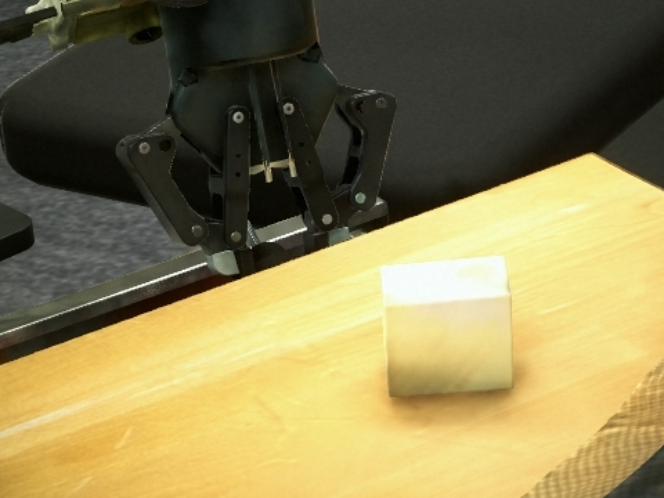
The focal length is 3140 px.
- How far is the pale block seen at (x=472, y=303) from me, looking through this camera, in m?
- ~1.31 m
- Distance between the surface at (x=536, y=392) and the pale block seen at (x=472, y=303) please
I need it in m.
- ~0.05 m
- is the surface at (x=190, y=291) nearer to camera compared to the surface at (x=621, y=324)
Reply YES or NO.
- NO
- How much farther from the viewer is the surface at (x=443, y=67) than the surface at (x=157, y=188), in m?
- ~1.05 m
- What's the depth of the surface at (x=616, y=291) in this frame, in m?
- ~1.41 m
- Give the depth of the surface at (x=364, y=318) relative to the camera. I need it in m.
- ~1.40 m
